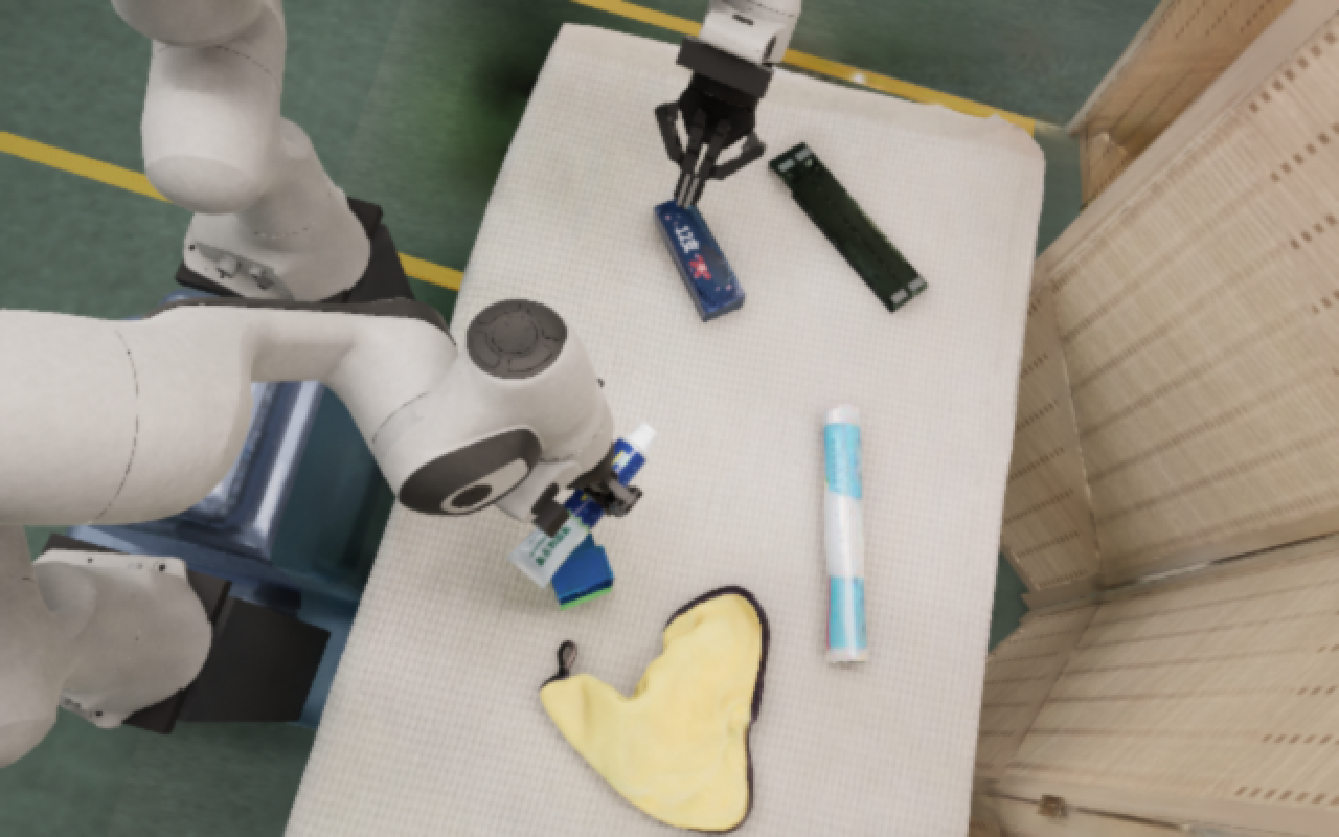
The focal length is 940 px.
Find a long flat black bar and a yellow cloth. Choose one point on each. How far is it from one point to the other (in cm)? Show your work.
Long flat black bar: at (892, 281), depth: about 125.3 cm
Yellow cloth: at (685, 691), depth: about 103.7 cm
Gap across the image: about 56.1 cm
Depth gap = 125.3 - 103.7 = 21.6 cm
Total distance = sqrt(gap across the image^2 + depth gap^2) = sqrt(56.1^2 + 21.6^2) = 60.1 cm
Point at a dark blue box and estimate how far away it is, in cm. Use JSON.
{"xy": [720, 289], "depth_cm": 120.0}
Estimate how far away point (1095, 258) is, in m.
1.255
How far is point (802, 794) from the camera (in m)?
1.057
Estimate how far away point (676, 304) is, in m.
1.228
